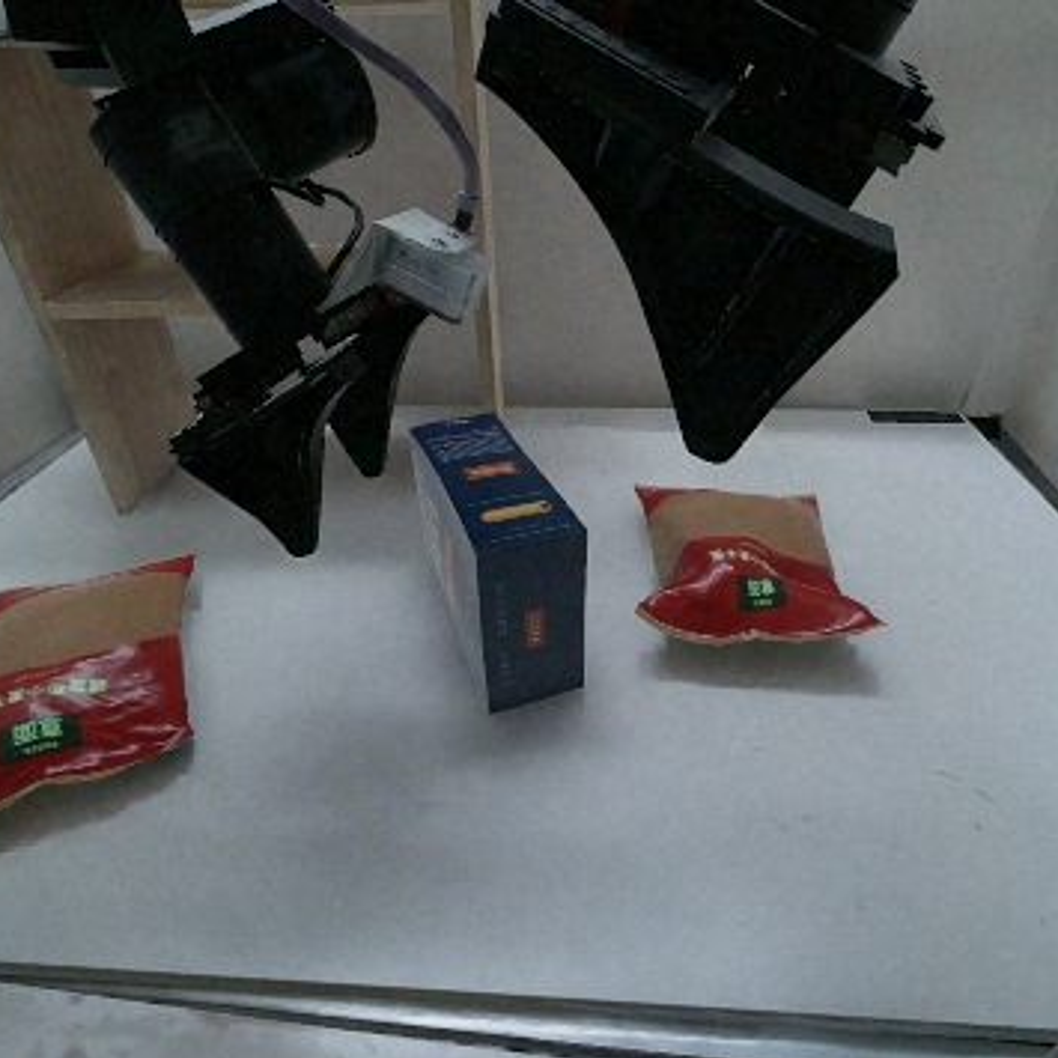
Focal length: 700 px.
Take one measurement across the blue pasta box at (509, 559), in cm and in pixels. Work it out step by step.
True span ≈ 23.1 cm
Edge pixels: (469, 417), (549, 696)
Span in the image = √((549 - 469)² + (696 - 417)²) = 290 px
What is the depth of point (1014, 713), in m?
0.492
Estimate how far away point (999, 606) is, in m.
0.585
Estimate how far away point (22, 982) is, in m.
0.379
